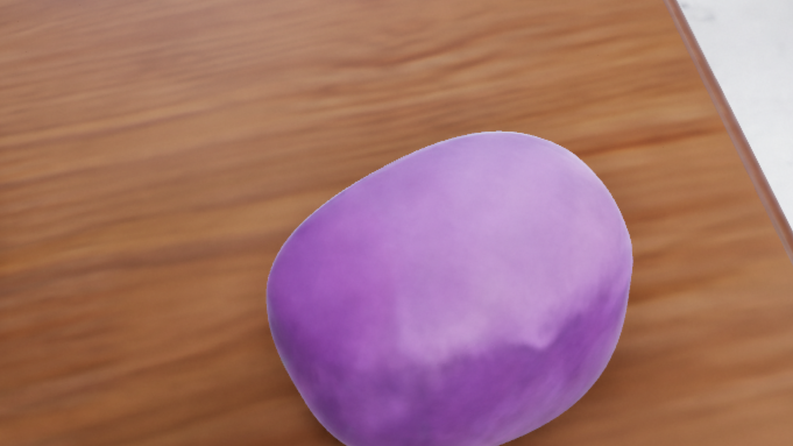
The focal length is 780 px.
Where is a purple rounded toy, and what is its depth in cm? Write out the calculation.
Pixel: (443, 313)
Edges: (292, 381), (622, 216)
Span in pixels = sqrt((622 - 292)^2 + (381 - 216)^2) = 369 px
Actual span: about 6.3 cm
Depth = focal length * actual span / span in pixels = 780 * 6.3 / 369 = 13.3 cm
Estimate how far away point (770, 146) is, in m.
1.097
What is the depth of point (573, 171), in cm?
13.6
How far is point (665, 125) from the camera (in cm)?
20.4
